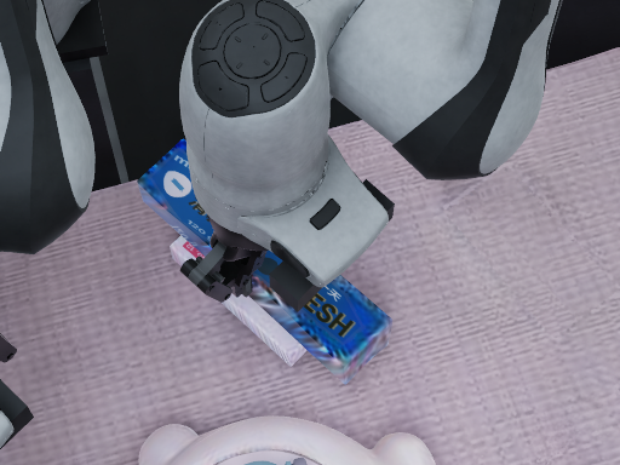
**Question:** how far the spot at (x=458, y=4) from the spot at (x=89, y=85)
(in centimeters)
**Answer:** 48.7cm

**Question:** What's the range from the camera to the spot at (x=458, y=4)? (in centimeters)
**Answer:** 96.0cm

**Question:** What's the distance to the spot at (x=336, y=340) from the camera position? (in centimeters)
**Answer:** 118.5cm

**Question:** Need the closer of the spot at (x=306, y=325) and the spot at (x=308, y=242) to the camera.
**Answer:** the spot at (x=308, y=242)

**Question:** Please tell me the depth of the spot at (x=283, y=55) as seen from the camera. (in centimeters)
**Answer:** 90.4cm

**Question:** Report the point-to-point distance between the spot at (x=308, y=242) and the spot at (x=35, y=42). (in centimeters)
**Answer:** 26.9cm

**Question:** please estimate depth for the spot at (x=89, y=85)
(in centimeters)
**Answer:** 136.6cm

**Question:** What depth would a depth sensor at the camera report for the spot at (x=35, y=42)? (in centimeters)
**Answer:** 81.2cm

